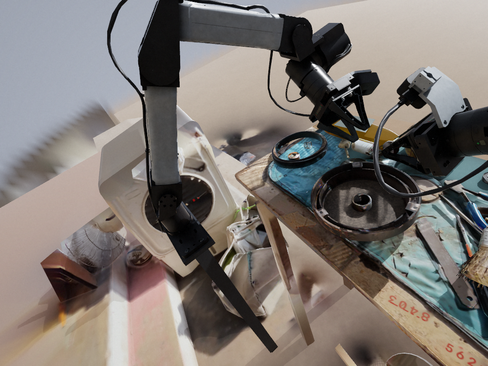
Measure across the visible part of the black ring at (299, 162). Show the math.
Actual size ≈ 15.6 cm
Opposite edges: (272, 159), (326, 141)
Size in pixels = sqrt((326 - 272)^2 + (159 - 141)^2) = 57 px
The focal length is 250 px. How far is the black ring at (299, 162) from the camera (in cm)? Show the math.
Distance = focal length * actual size / size in pixels = 250 * 15.6 / 57 = 68.4 cm
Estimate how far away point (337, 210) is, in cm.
50.2
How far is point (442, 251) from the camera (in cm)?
39.6
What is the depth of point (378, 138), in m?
0.30
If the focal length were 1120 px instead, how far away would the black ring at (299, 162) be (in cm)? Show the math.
Distance = focal length * actual size / size in pixels = 1120 * 15.6 / 57 = 306.5 cm
